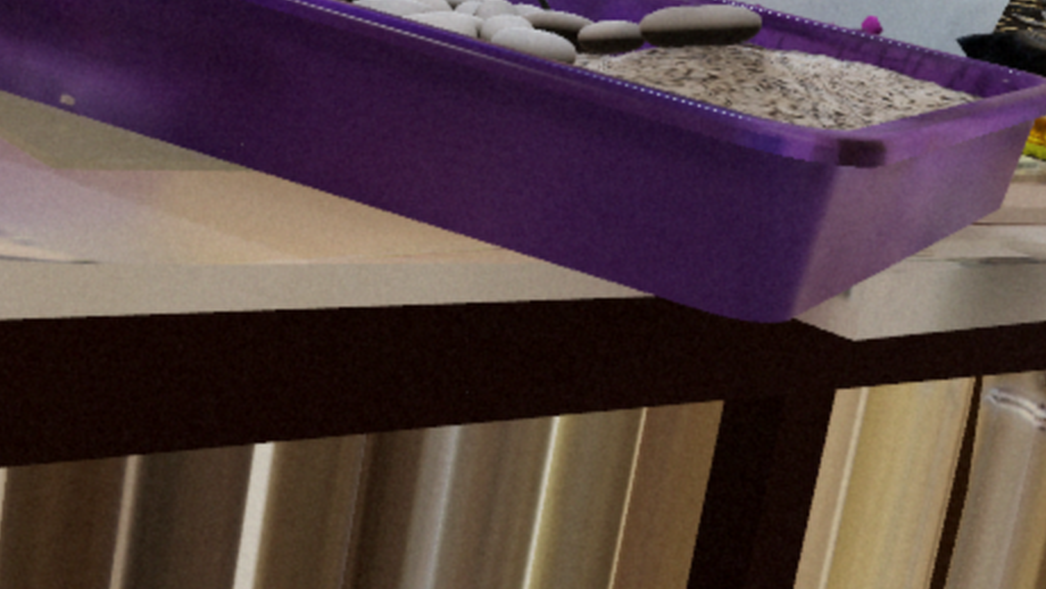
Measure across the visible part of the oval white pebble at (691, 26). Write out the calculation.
Physical span ≈ 3.3 cm
Edge pixels: (638, 26), (761, 26)
Span in the image = 761 - 638 = 123 px
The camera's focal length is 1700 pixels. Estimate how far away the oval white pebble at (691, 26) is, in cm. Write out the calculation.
Depth = focal length × physical span / span in the image = 1700 × 3.3 / 123 = 45.6 cm
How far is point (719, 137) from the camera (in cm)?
31.5
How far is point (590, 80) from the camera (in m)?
0.331
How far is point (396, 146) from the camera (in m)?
0.372
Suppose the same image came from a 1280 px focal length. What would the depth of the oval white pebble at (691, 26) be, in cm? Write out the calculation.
Depth = focal length × physical span / span in the image = 1280 × 3.3 / 123 = 34.3 cm
